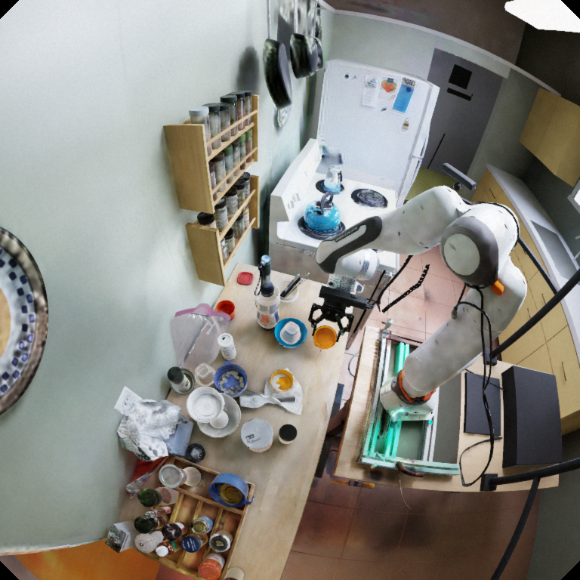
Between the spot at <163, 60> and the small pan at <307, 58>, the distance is 660 millimetres.
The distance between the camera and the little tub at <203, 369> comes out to 816 millimetres.
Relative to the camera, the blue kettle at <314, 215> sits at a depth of 1280 millimetres.
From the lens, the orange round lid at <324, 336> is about 898 millimetres away.
